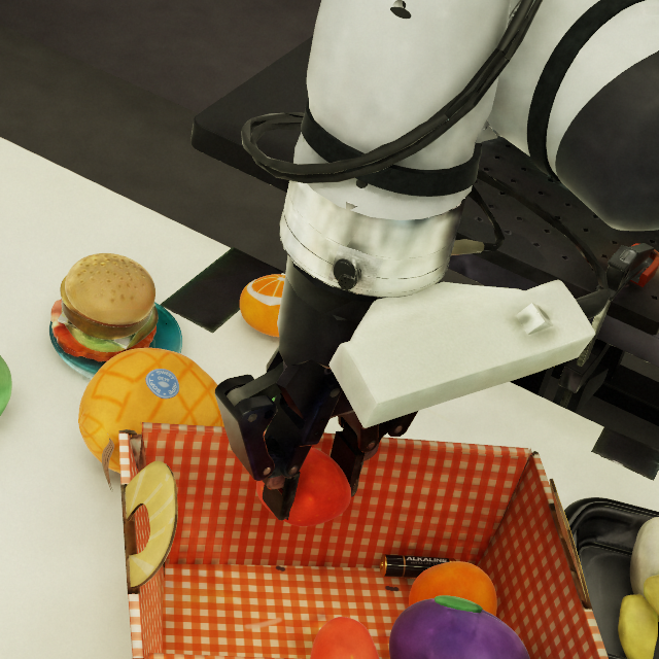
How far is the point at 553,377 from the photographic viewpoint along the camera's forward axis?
2.431 m

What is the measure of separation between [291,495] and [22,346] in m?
0.333

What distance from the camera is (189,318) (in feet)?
3.702

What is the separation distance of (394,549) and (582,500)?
149 mm

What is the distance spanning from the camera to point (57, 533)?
0.930 metres

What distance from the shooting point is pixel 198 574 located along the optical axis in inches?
35.88

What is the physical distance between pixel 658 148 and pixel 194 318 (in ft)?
1.837

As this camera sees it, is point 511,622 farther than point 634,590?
No

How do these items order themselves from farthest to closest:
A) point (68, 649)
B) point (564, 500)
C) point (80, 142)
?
point (80, 142) → point (564, 500) → point (68, 649)

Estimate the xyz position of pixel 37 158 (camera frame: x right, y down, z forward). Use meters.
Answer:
(-0.254, -0.149, 1.263)

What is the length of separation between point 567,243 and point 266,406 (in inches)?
19.14

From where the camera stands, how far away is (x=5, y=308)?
43.13 inches

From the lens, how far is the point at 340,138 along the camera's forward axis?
662mm

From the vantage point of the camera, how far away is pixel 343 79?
64.2 cm

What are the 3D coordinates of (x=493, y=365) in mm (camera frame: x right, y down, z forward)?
(77, 17, 681)

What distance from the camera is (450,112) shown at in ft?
2.091

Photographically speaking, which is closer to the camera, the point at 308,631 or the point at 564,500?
the point at 308,631

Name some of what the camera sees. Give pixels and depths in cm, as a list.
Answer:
- toy hamburger [109,292]: 103.0 cm
